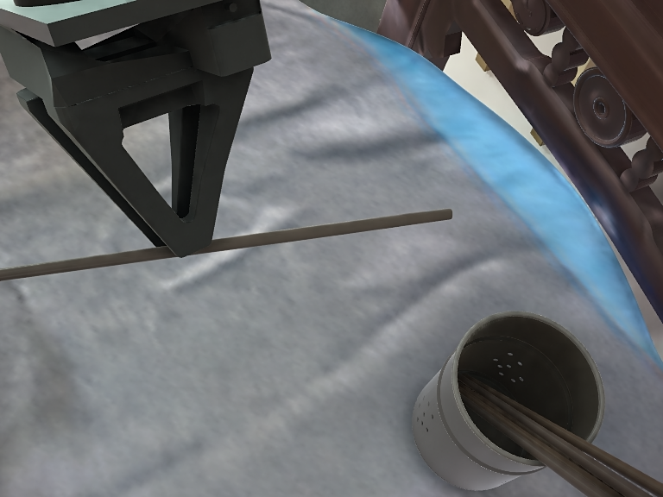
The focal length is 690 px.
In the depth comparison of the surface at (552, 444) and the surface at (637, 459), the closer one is the surface at (552, 444).
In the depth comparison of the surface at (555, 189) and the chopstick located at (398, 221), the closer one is the chopstick located at (398, 221).
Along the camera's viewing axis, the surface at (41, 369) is 42.7 centimetres out.
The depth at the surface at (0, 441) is 40.5 centimetres.
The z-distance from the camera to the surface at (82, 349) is 43.7 centimetres.
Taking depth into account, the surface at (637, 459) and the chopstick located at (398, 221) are 26.0 centimetres apart.
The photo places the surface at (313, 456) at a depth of 42.8 centimetres.
